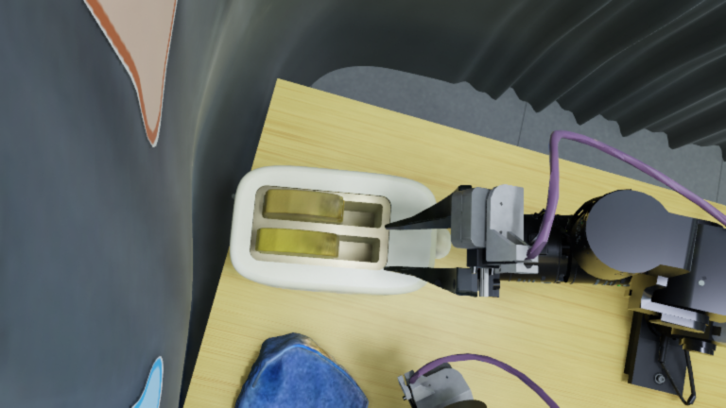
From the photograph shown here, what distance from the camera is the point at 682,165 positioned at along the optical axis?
1695 mm

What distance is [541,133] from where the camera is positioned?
1669mm

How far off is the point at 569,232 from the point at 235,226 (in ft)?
1.154

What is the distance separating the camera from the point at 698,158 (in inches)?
67.04

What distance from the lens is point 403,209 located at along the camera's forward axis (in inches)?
26.17

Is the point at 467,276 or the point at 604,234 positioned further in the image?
the point at 467,276

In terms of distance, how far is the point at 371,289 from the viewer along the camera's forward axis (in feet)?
2.128

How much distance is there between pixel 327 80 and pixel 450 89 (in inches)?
13.65

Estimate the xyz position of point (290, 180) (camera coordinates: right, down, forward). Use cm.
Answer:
(-8.1, -2.6, 65.7)

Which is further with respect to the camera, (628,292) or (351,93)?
(351,93)

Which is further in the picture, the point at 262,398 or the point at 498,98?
the point at 498,98

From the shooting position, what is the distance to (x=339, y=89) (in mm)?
1632

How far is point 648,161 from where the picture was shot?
1.687 meters

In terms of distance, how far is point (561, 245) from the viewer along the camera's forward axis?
1.566 ft

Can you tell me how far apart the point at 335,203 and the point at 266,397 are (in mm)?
286

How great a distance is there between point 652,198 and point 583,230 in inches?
1.94

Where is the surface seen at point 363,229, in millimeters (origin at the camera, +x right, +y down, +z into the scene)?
(1, 29, 663)
